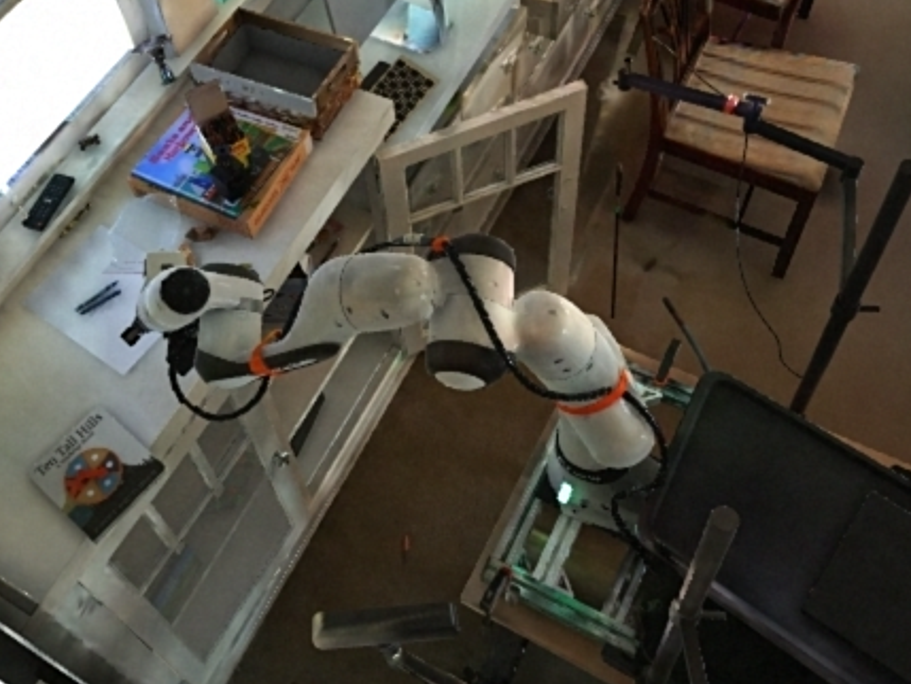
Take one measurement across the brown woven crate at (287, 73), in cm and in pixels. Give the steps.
Real size ≈ 32.4 cm
Edge pixels: (210, 39), (352, 97)
Size in the image = √((352 − 210)² + (97 − 39)²) = 153 px
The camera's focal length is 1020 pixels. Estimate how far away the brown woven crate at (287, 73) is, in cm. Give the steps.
Distance from the camera = focal length × real size ÷ size in the image = 1020 × 32.4 ÷ 153 = 216.0 cm
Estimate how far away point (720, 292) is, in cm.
300.9
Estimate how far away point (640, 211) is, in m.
3.219
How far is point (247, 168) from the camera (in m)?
1.987
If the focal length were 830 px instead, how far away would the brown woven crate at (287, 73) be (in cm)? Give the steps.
Distance from the camera = focal length × real size ÷ size in the image = 830 × 32.4 ÷ 153 = 175.8 cm
